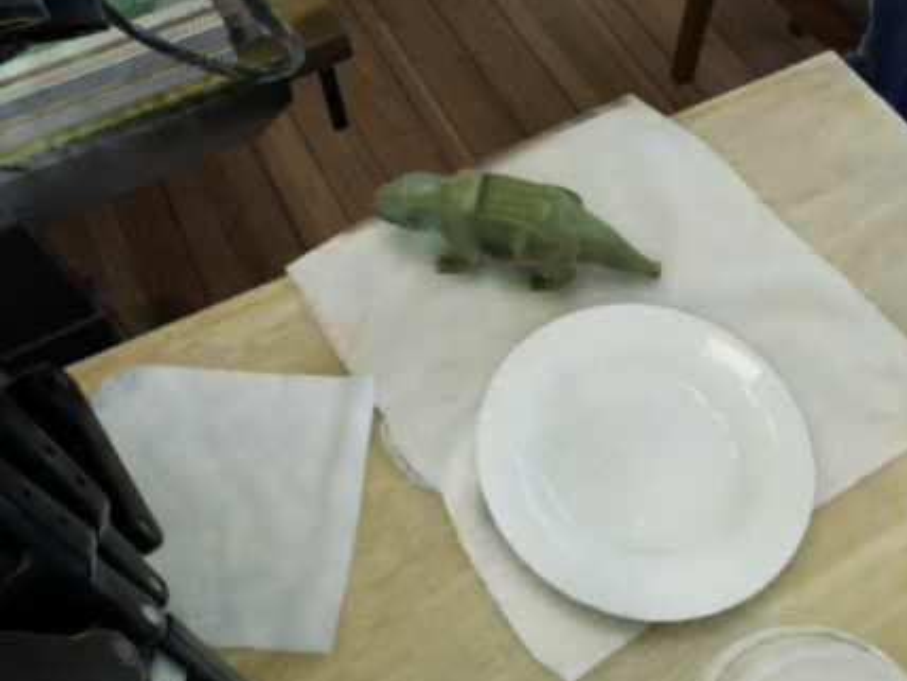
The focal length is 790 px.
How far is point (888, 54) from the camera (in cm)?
105.6
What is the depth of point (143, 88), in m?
0.582
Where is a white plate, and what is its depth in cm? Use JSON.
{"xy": [617, 442], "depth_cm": 42.1}
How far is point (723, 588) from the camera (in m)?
0.371
